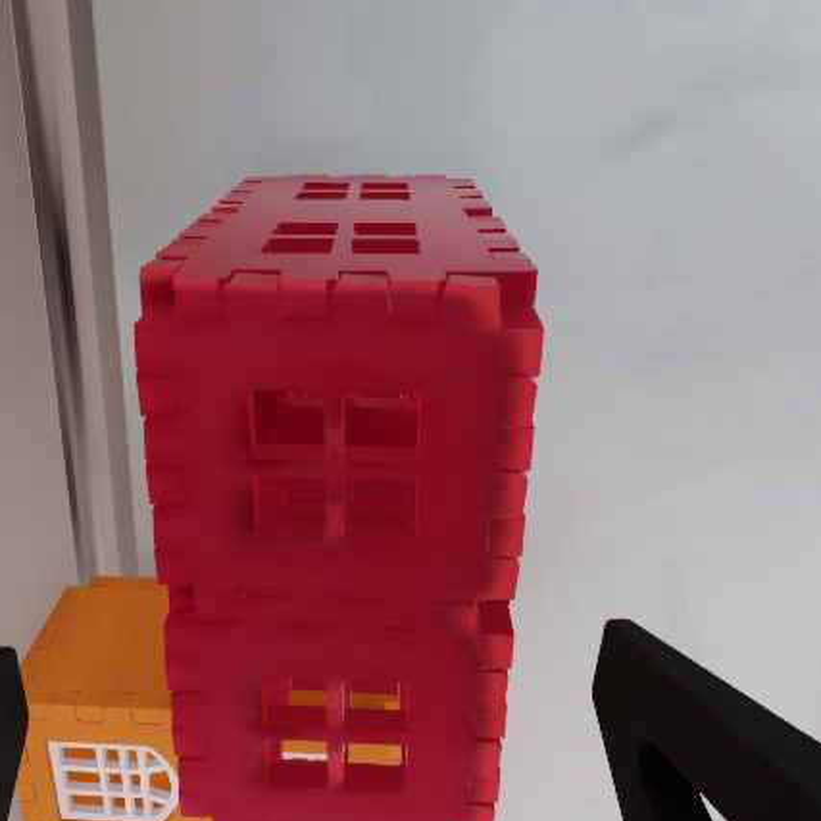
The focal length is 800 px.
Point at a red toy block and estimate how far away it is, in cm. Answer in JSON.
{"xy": [420, 352], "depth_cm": 10.3}
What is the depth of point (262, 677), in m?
0.127
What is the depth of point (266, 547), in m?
0.116
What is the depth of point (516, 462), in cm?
10.8
